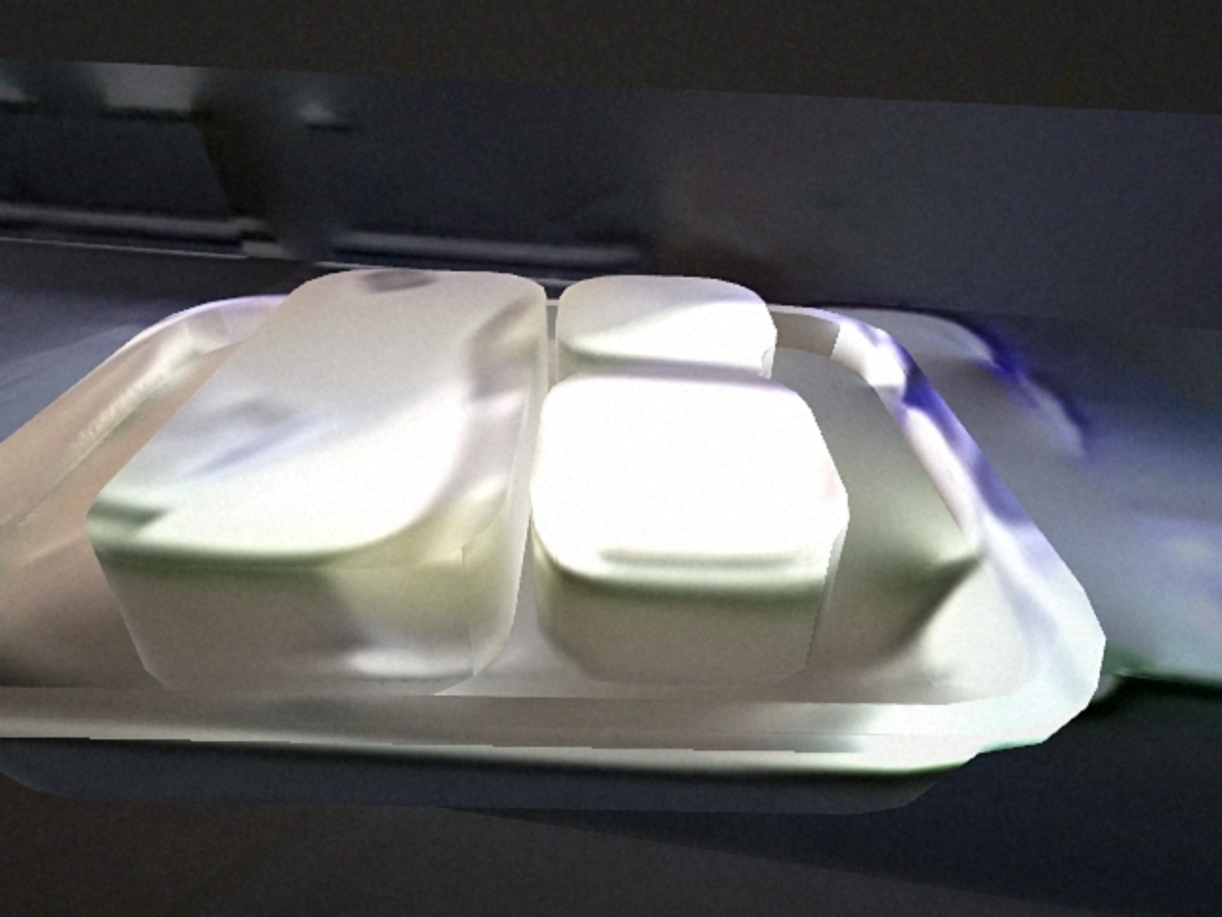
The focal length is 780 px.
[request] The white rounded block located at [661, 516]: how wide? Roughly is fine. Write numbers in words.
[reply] six centimetres
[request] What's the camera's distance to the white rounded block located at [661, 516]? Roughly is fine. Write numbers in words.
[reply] fourteen centimetres
